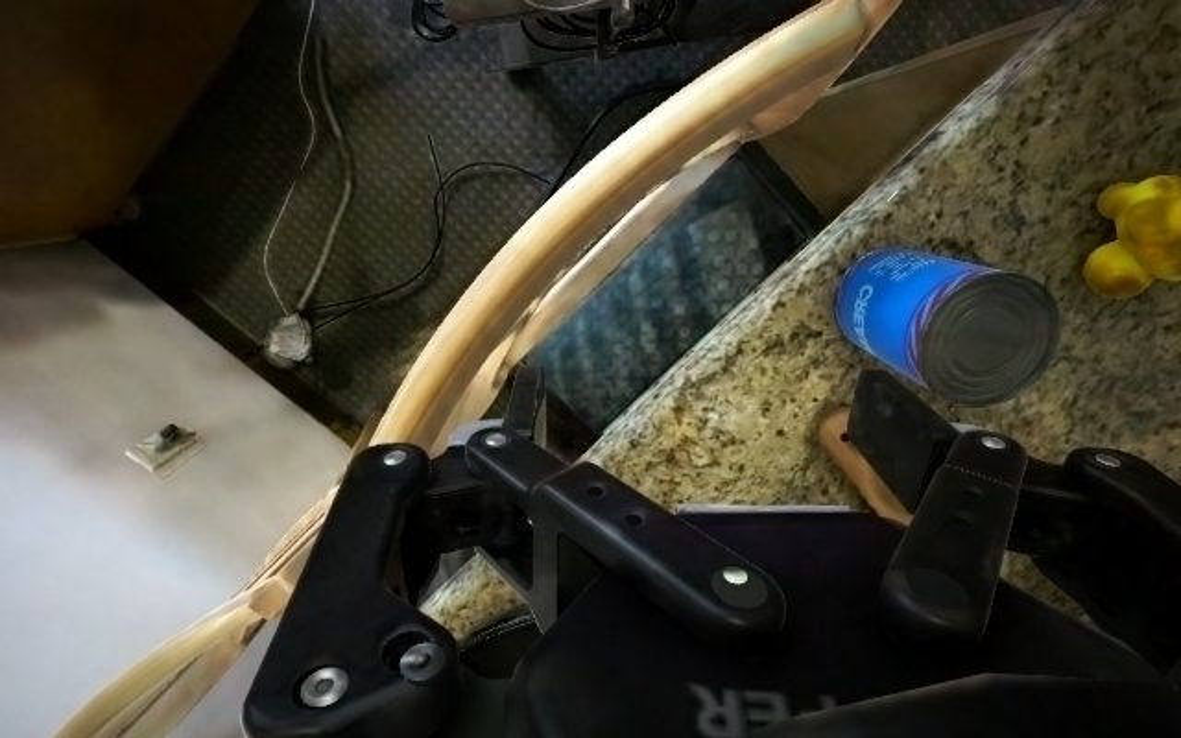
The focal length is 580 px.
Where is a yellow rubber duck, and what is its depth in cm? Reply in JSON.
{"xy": [1154, 203], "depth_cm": 35.1}
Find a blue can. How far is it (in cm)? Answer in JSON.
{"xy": [964, 351], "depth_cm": 31.1}
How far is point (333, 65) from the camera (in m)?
1.229
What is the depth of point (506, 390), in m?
1.466
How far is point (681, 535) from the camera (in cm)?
8.3
